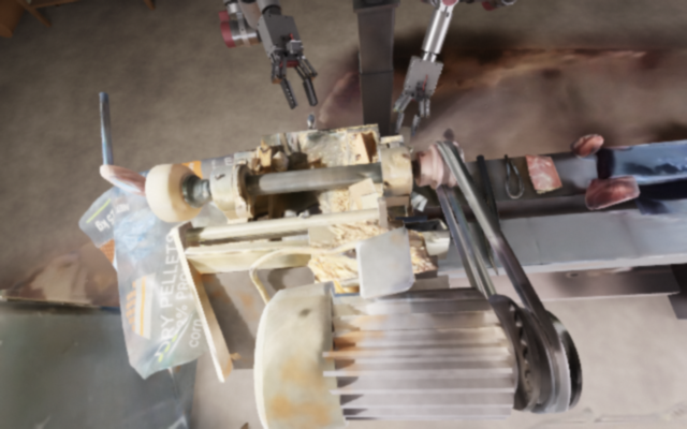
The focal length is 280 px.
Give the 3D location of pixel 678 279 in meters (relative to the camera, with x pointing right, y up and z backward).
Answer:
(1.752, -0.339, -1.460)

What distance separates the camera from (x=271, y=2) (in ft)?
2.110

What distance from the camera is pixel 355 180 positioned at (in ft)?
1.913

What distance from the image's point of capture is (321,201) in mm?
671

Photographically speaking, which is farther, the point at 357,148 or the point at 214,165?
the point at 214,165

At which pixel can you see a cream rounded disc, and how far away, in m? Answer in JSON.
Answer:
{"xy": [163, 187], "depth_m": 0.567}

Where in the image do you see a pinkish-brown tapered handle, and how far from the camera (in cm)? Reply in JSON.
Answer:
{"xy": [123, 180], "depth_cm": 70.3}

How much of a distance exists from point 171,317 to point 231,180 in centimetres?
50.4

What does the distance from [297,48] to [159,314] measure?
2.643 feet

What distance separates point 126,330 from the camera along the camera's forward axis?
83.5cm

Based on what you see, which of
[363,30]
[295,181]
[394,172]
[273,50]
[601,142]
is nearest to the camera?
[394,172]

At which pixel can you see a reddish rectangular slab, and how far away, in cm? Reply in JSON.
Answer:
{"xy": [546, 175], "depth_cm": 88.9}

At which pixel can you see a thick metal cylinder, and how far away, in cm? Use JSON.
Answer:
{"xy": [282, 182], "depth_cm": 59.0}

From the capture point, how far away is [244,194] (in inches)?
23.09

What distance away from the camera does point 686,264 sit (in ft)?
4.658

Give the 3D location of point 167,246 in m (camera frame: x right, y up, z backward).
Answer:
(-0.544, -0.098, -0.867)

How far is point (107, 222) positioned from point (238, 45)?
74.5 cm

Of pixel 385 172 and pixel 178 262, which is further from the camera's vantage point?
pixel 178 262

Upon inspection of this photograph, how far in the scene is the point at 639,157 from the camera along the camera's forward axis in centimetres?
83.2

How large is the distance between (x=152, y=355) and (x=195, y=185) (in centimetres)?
51.1

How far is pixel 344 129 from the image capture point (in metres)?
0.730
